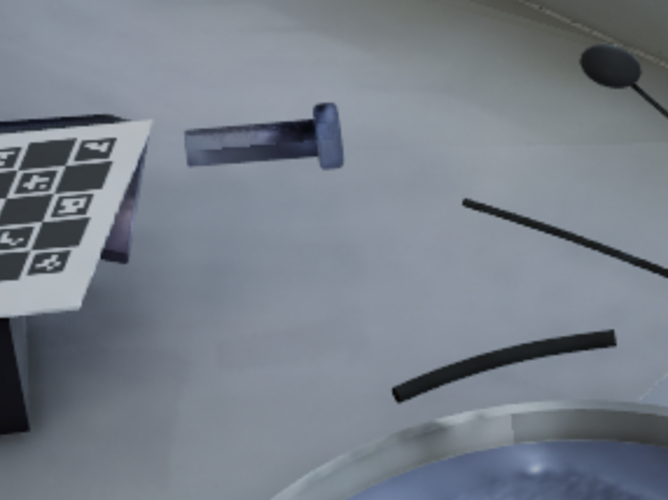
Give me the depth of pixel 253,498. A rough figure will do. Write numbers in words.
two hundred thirty-nine centimetres
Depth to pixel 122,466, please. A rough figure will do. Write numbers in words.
two hundred forty-two centimetres
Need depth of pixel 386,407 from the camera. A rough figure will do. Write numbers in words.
two hundred forty-three centimetres
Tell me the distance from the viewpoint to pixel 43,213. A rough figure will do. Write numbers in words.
two hundred forty-three centimetres
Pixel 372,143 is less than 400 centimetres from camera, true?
yes
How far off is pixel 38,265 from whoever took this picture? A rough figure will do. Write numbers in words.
two hundred forty-one centimetres
